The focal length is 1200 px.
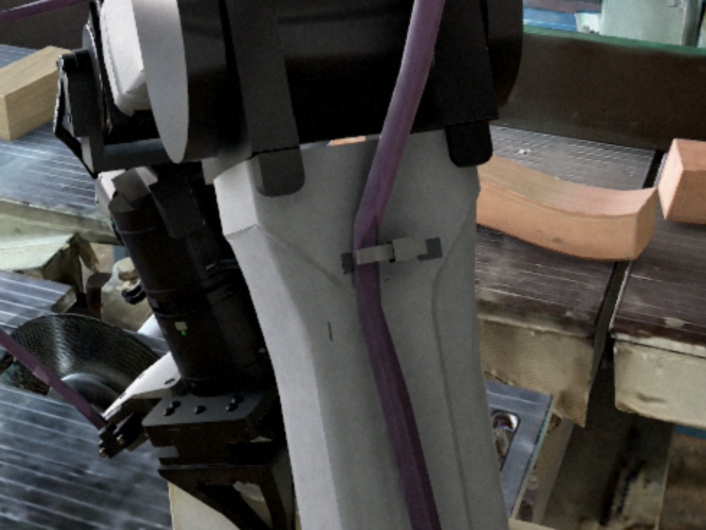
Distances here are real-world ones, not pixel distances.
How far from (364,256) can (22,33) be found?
1.112 metres

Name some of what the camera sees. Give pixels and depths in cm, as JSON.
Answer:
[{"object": "curved wood block", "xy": [533, 197], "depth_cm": 94.3}]

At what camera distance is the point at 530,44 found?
44.00 inches

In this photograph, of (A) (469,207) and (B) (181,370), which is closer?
(A) (469,207)

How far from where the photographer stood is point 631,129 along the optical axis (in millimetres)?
1122

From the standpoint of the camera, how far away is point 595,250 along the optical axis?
937 millimetres

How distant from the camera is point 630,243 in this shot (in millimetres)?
921

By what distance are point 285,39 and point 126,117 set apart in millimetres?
243

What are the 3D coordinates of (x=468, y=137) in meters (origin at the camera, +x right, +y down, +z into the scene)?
(0.029, -0.032, 0.308)

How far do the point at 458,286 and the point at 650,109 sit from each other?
0.845 m

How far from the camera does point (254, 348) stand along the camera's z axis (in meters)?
0.588

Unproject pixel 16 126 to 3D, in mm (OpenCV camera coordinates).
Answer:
(-313, -129, 1106)

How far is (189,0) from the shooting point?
0.287 meters

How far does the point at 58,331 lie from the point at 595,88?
0.558 metres

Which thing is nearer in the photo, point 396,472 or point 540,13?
point 396,472

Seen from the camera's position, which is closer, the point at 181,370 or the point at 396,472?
the point at 396,472

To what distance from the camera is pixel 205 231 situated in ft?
1.852

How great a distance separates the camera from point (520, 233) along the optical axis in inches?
37.79
